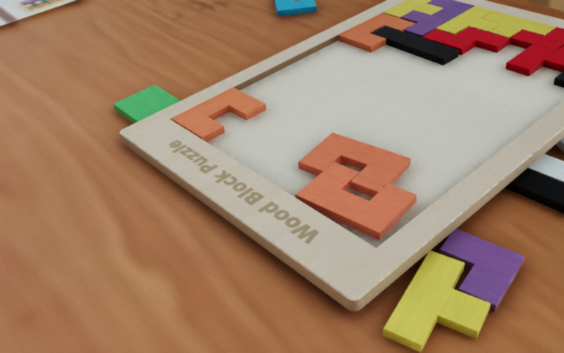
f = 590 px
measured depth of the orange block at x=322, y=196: 10.5 inches
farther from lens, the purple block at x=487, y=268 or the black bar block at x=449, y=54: the black bar block
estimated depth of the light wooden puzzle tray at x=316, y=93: 13.7 inches
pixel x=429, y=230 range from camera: 9.6 inches
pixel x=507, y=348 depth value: 8.3 inches
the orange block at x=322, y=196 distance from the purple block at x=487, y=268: 3.0 inches
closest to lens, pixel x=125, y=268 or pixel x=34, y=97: pixel x=125, y=268
